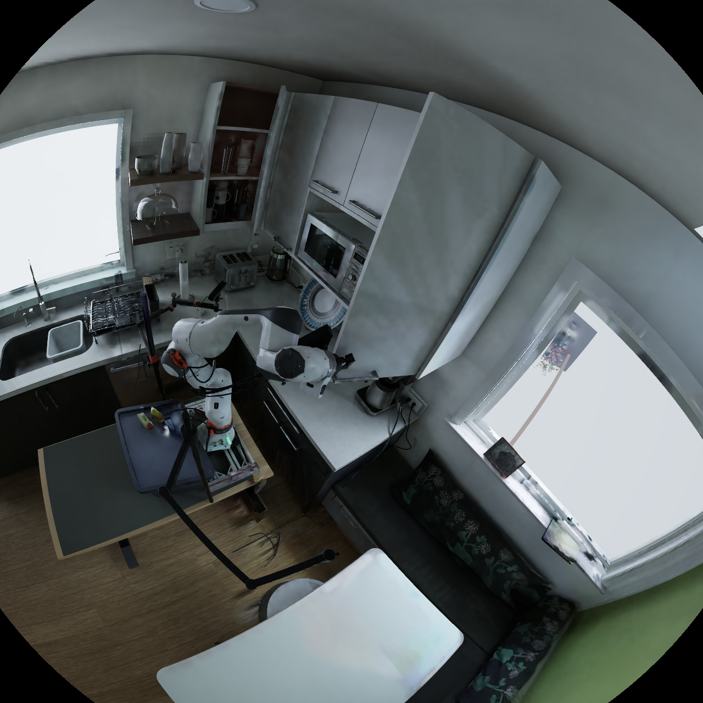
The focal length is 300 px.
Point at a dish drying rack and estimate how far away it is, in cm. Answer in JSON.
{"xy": [130, 307], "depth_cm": 154.3}
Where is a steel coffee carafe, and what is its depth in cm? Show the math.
Pixel: (373, 396)
Endpoints: (370, 385), (393, 397)
Size in pixels = sqrt((393 - 370)^2 + (397 - 385)^2) = 26 px
Actual size ≈ 14.2 cm
Distance from the camera = focal length * actual size / size in pixels = 300 * 14.2 / 26 = 163.8 cm
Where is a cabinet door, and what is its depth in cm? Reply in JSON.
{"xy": [344, 143], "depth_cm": 110.5}
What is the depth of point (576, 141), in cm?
64.4
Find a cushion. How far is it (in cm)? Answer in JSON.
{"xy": [551, 619], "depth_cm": 97.2}
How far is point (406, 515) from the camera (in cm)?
161.7
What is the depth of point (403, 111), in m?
0.849
